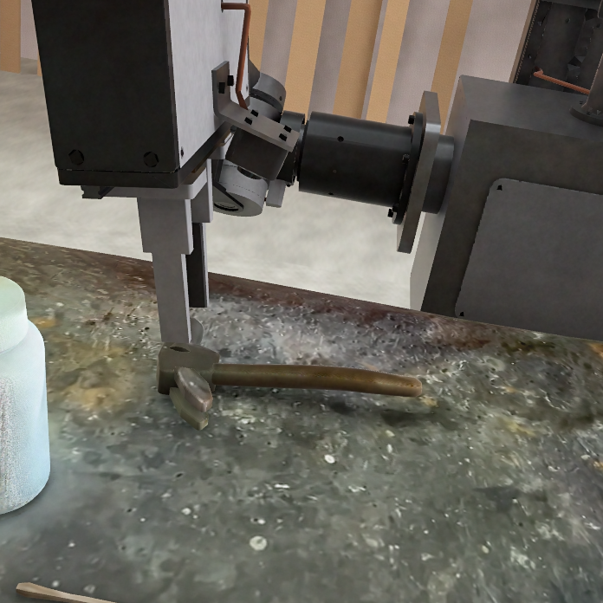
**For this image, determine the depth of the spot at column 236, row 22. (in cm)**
36 cm

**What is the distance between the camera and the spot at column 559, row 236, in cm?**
81 cm

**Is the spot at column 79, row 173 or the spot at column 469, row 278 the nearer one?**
the spot at column 79, row 173

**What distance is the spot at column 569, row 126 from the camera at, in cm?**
79 cm

